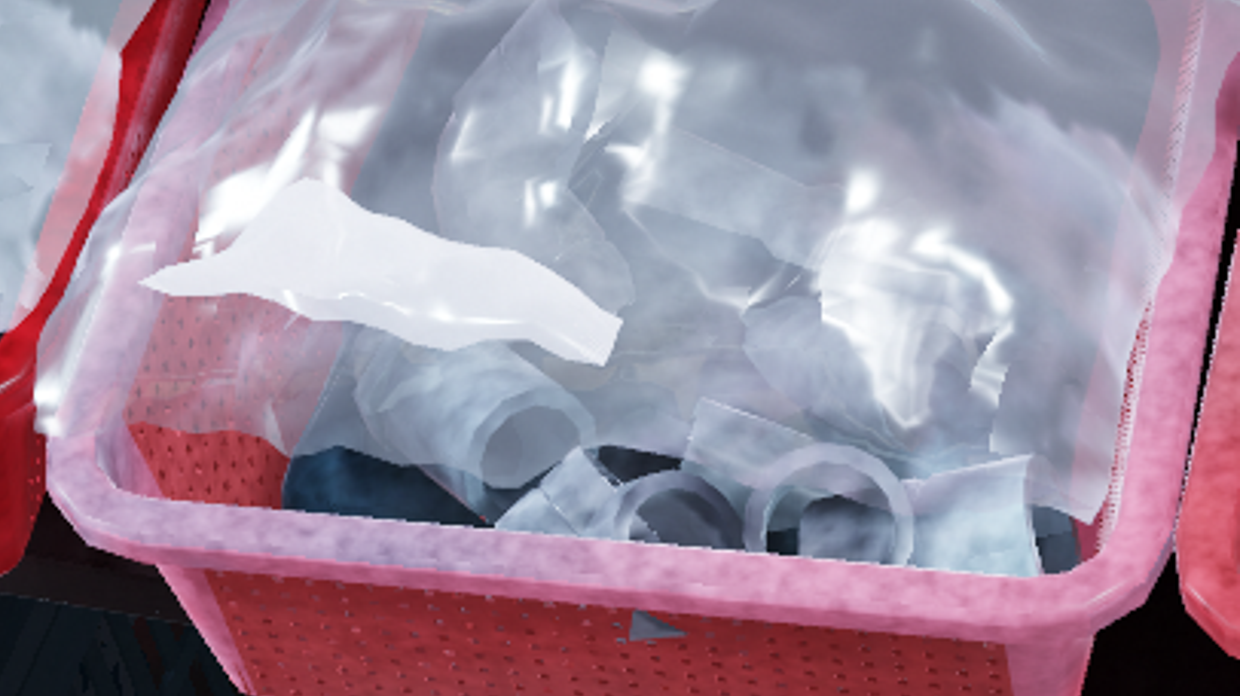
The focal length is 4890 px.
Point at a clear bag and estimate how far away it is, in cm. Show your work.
Position in the image: (368, 218)
Edges: (140, 161), (1178, 231)
Span in the image = √((1178 − 140)² + (231 − 161)²) = 1040 px
Actual span ≈ 26.1 cm
Distance from the camera = focal length × actual span ÷ span in the image = 4890 × 26.1 ÷ 1040 = 122.7 cm
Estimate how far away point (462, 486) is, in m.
1.26
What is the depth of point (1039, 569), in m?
1.19
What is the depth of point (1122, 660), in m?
1.28
